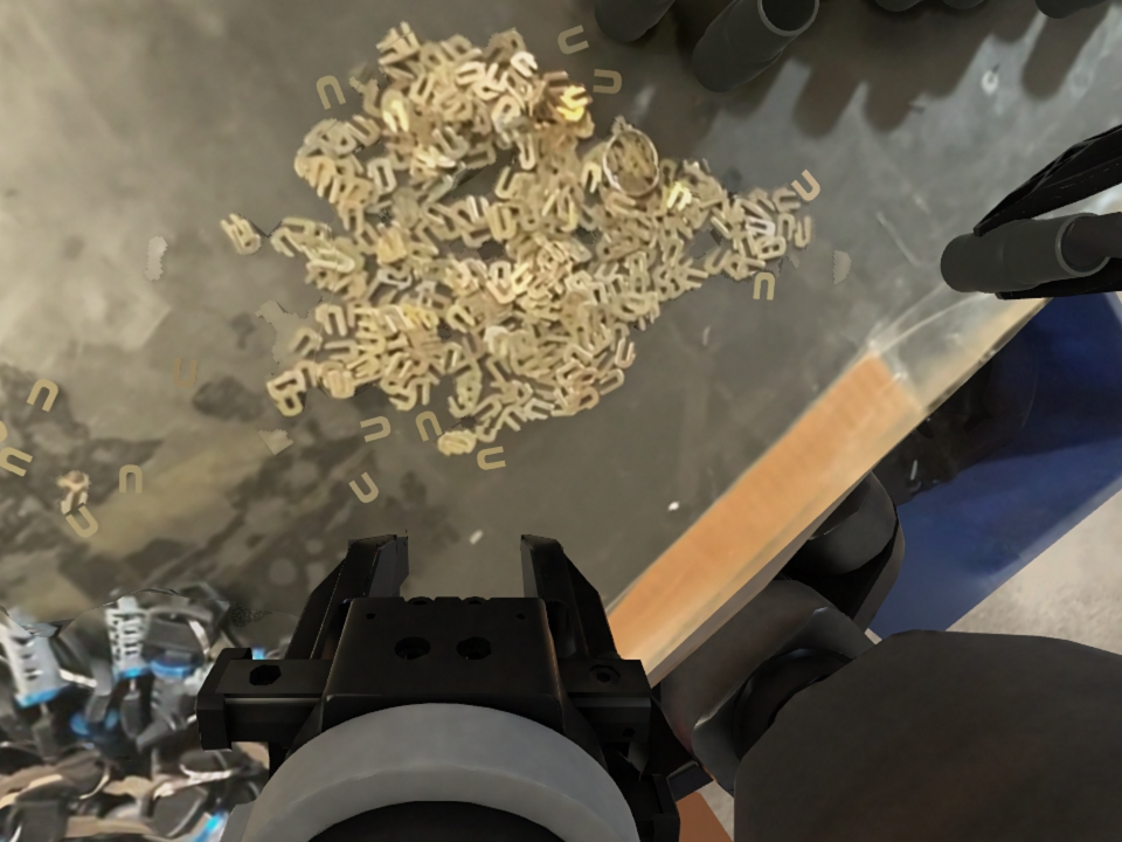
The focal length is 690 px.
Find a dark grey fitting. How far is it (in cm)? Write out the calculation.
Location: (1036, 244)
Opposite edges: (1015, 220), (1030, 288)
Apparent size = √((1030 − 1015)² + (288 − 220)²) = 70 px
True size ≈ 2.6 cm
Depth = focal length × true size / apparent size = 690 × 2.6 / 70 = 25.6 cm
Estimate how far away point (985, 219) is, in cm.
26.0
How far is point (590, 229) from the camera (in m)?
0.264
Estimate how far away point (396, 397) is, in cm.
26.7
